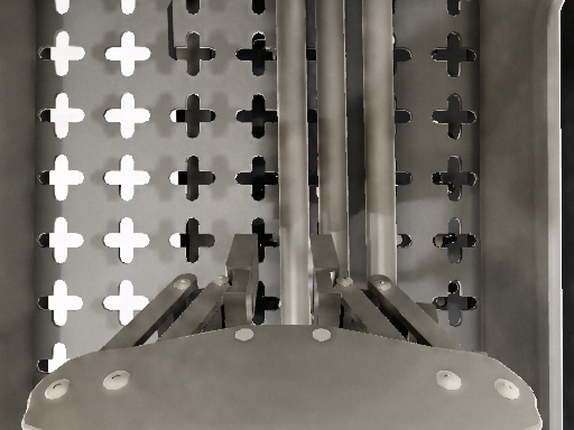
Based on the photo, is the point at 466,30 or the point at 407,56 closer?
the point at 466,30

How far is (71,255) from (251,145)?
0.291 feet

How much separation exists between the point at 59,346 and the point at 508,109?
30.7cm

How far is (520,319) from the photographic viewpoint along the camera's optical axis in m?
0.146

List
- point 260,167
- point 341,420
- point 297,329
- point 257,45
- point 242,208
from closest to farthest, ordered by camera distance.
point 341,420 → point 297,329 → point 242,208 → point 260,167 → point 257,45

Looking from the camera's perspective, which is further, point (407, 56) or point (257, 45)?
point (257, 45)

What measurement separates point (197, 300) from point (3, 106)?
11.6 cm

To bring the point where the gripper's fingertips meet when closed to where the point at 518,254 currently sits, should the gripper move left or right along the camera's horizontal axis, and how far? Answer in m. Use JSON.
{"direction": "right", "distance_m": 0.084}

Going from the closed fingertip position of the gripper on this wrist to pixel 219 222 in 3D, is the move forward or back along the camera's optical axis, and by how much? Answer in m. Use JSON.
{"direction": "forward", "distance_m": 0.036}

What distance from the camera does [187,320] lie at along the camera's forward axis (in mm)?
97

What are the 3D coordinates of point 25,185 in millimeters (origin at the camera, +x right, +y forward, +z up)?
(-106, 167, 12)

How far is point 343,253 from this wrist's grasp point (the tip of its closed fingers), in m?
0.038

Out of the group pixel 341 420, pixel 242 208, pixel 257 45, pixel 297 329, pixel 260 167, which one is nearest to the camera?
pixel 341 420

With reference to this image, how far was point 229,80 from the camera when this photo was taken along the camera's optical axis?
6.86 inches

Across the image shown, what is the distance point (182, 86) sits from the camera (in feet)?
0.571

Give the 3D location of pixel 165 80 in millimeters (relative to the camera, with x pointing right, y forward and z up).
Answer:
(-51, 174, 57)

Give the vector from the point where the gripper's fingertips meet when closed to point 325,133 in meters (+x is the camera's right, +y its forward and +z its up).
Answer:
(0.017, 0.029, 0.048)

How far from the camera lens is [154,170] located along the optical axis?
17.4 centimetres

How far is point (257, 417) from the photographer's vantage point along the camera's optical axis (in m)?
0.068

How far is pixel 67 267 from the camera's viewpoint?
173 mm

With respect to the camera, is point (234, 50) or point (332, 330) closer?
point (332, 330)

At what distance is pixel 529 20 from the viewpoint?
142 mm

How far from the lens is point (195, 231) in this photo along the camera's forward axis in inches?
7.68

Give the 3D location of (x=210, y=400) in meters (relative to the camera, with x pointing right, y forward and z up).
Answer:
(-0.013, 0.071, -0.032)

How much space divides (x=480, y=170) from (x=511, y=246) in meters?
0.038

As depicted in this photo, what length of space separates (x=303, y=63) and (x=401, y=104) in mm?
45

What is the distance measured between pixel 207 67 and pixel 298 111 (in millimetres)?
44
